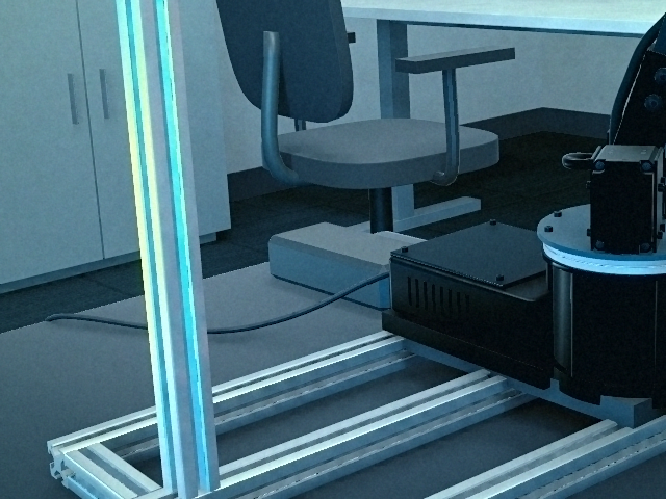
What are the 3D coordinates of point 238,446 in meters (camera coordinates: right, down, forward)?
(-0.051, 0.108, 0.707)

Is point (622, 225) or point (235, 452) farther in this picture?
point (235, 452)

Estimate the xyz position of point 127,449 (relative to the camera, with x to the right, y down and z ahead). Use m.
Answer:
(-0.108, 0.105, 0.683)

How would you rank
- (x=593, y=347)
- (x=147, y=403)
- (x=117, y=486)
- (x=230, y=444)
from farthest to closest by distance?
(x=147, y=403), (x=230, y=444), (x=593, y=347), (x=117, y=486)

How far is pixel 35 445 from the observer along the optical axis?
724 mm

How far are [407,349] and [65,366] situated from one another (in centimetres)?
23.0

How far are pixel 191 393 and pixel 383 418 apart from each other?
12.9cm

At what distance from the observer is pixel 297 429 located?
0.725 meters

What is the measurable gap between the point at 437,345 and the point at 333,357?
0.063m

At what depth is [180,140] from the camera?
564 millimetres

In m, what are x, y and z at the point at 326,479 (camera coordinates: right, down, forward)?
(-0.003, 0.116, 0.652)

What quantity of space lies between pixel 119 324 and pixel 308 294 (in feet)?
0.479

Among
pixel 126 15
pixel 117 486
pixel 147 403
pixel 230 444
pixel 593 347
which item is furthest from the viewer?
pixel 147 403

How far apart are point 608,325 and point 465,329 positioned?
0.101m

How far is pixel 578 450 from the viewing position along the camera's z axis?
24.91 inches

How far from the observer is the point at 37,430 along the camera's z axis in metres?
0.744

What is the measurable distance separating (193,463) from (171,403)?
0.101 ft

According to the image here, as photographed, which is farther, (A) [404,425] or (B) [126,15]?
(A) [404,425]

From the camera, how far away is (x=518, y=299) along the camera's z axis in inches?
27.34

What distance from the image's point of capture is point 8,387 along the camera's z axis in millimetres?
815

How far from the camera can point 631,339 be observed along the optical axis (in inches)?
25.68

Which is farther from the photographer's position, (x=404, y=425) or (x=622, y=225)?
(x=404, y=425)

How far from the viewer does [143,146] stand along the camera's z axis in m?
0.570
